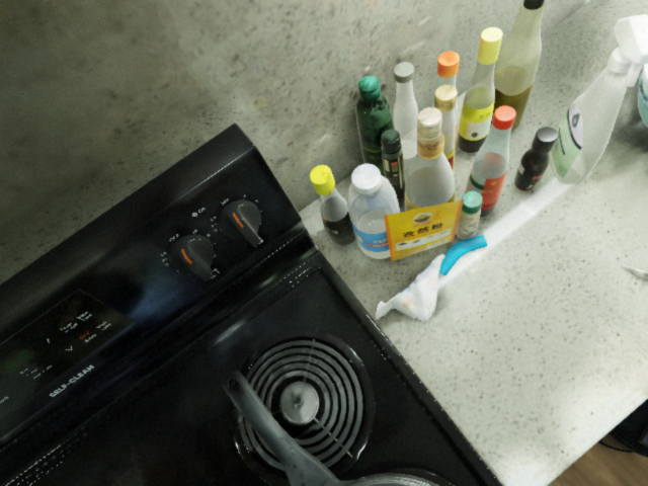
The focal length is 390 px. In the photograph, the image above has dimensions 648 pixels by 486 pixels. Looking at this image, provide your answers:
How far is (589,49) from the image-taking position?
80.8 cm

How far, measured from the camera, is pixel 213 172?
1.440 feet

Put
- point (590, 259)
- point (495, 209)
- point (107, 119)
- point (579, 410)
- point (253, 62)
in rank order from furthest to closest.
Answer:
point (495, 209) > point (590, 259) > point (579, 410) > point (253, 62) > point (107, 119)

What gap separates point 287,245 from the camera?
0.603 meters

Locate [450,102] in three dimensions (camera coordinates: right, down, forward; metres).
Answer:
(0.172, -0.192, 0.529)

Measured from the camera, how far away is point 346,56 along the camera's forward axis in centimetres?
57.2

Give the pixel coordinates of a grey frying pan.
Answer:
(296, 471)

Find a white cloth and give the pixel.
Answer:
(420,306)

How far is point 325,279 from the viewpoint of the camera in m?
0.667

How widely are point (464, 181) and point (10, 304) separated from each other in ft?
2.357

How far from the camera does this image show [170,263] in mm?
480

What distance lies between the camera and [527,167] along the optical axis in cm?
64.9

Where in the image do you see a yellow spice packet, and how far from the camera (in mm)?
(441,218), 595 mm

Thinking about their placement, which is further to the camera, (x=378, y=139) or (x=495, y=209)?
(x=495, y=209)

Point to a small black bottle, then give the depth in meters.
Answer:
(541,141), 0.591 meters

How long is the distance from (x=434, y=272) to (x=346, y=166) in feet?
0.930

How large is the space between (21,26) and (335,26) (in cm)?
35.2

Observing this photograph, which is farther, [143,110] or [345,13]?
[345,13]

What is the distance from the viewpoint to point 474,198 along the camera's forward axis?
60.0cm

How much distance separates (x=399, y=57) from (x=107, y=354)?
2.057ft

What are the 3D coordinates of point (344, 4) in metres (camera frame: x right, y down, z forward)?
(0.027, -0.313, 0.507)
